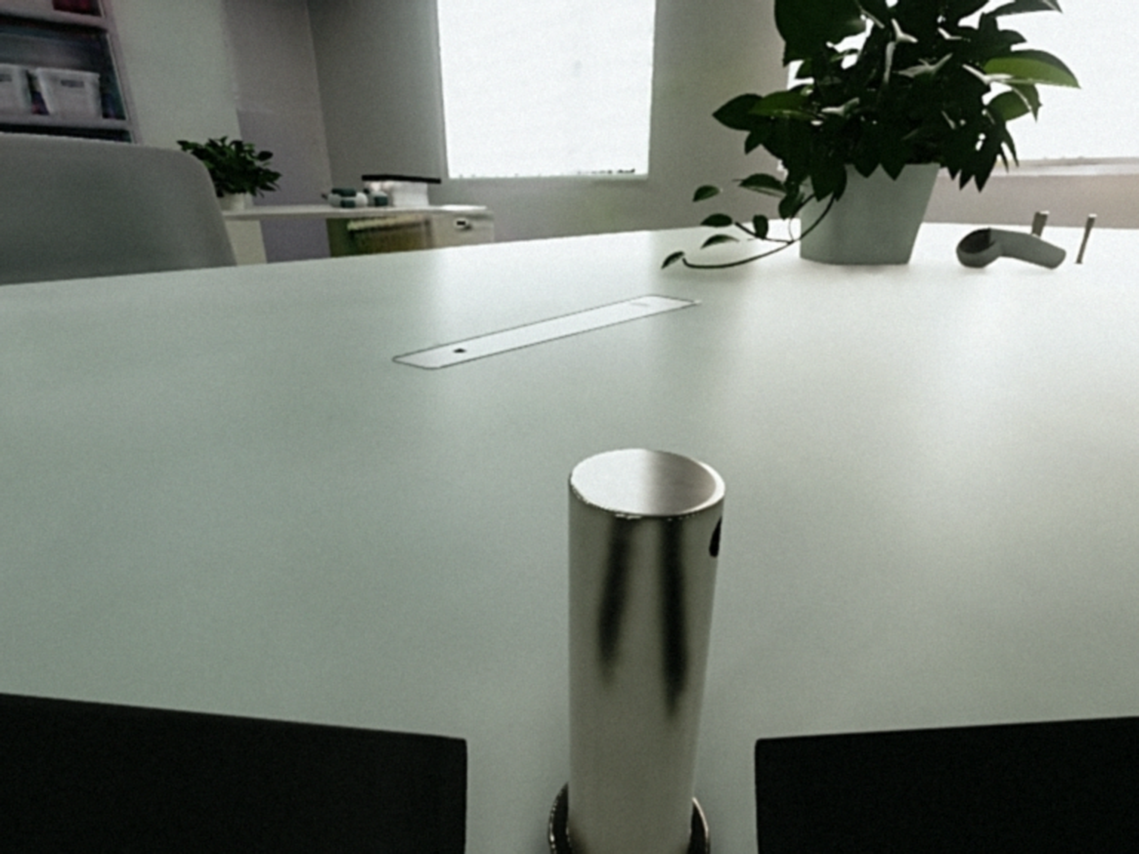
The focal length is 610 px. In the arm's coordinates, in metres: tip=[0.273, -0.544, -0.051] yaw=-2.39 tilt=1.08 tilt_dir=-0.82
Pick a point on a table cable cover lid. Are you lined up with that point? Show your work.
Table cable cover lid: pixel (623, 316)
Spot straight below the gripper: below the picture
Gap right in the picture ≈ 0.040 m
Gap up in the picture ≈ 0.435 m
Picture right, in the arm's axes = (cos(yaw), sin(yaw)) = (cos(-2.39), sin(-2.39)) = (-0.731, -0.683)
Picture up, in the arm's axes = (-sin(yaw), cos(yaw)) = (0.683, -0.731)
Move = gap right × picture right + gap up × picture up = 0.040 × (-0.731, -0.683) + 0.435 × (0.683, -0.731) = (0.268, -0.345) m
Target = tip + move = (0.273, -0.544) + (0.268, -0.345) = (0.541, -0.889) m
Length of the move = √(0.268² + (-0.345)²) = 0.437 m
Lined up (within 0.02 m)? 0.437 ≥ 0.02, so no
